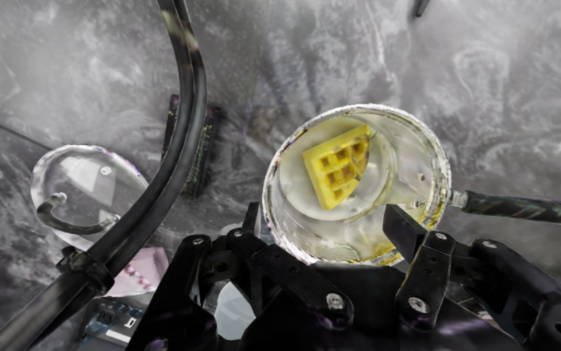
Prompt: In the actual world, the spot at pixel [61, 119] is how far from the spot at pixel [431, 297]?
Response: 0.406 metres

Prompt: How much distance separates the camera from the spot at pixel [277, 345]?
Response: 0.060 metres

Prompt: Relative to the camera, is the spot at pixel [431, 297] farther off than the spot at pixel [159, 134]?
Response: No

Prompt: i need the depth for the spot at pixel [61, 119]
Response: 0.284 metres

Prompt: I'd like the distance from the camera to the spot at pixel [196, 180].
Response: 0.281 metres

